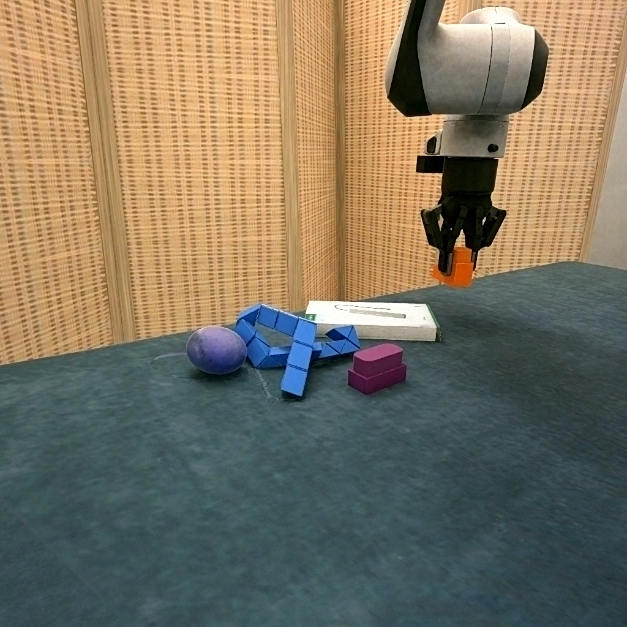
**Question:** i need the depth for the purple egg @ (229, 349)
**Answer:** 0.533 metres

**Question:** what is distance of the orange block @ (458, 272) to the camera
**Answer:** 0.703 metres

**Question:** Looking from the camera, how much further away is the spot at pixel (521, 205) than the blue snake puzzle @ (251, 338)?
**Answer:** 0.873 metres

**Question:** Could you estimate how far the spot at pixel (507, 204) is from the camera?
**Answer:** 1.462 metres

**Question:** So how far away from us is the spot at pixel (82, 122) in this picture?
**Answer:** 1.066 metres

**Question:** What's the depth of the magenta block @ (385, 364) in this frame?
**Answer:** 0.517 metres

